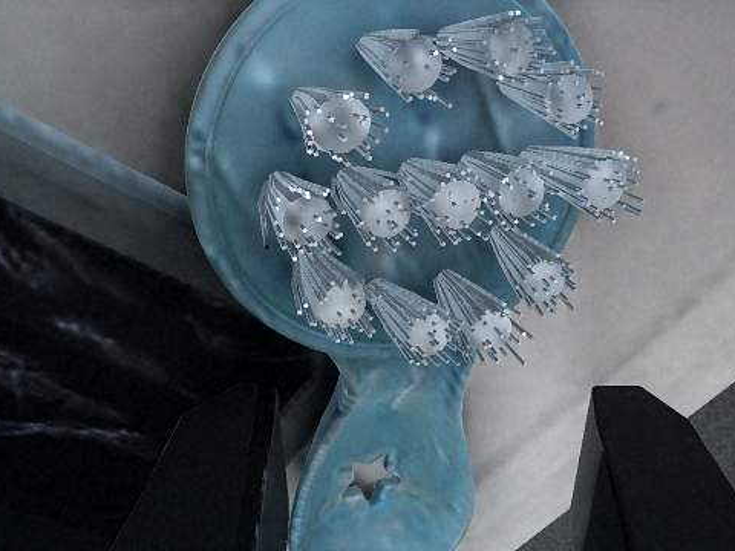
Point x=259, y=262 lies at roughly 8.6 cm from the camera.
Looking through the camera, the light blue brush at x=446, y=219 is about 7.5 cm away.
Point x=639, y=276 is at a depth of 11.4 cm.
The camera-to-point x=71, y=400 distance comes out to 12.3 cm.
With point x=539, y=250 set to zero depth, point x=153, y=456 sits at 4.9 cm.
